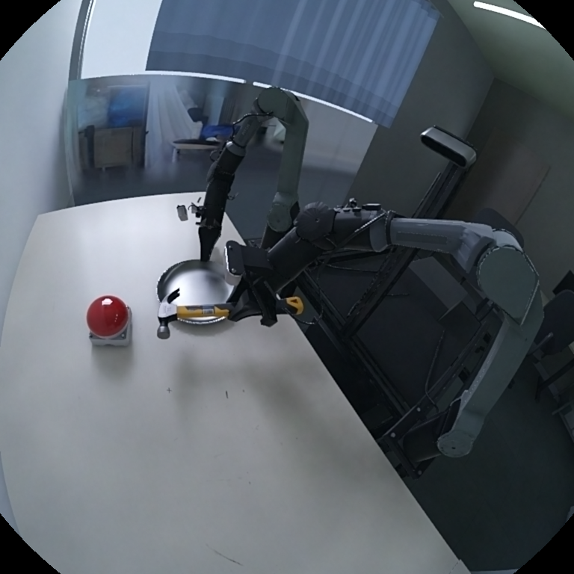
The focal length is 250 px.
Camera-to-red button located at column 105, row 326 range?
364 millimetres
Check which of the spot at pixel column 38, row 277 and the spot at pixel column 40, row 369 is farther from the camera.
the spot at pixel column 38, row 277
Report the point-to-point distance between the red button located at column 105, row 326 and the spot at pixel column 243, row 439.
310 millimetres
In this picture, how far from the camera is the spot at pixel column 288, row 407?
432 millimetres
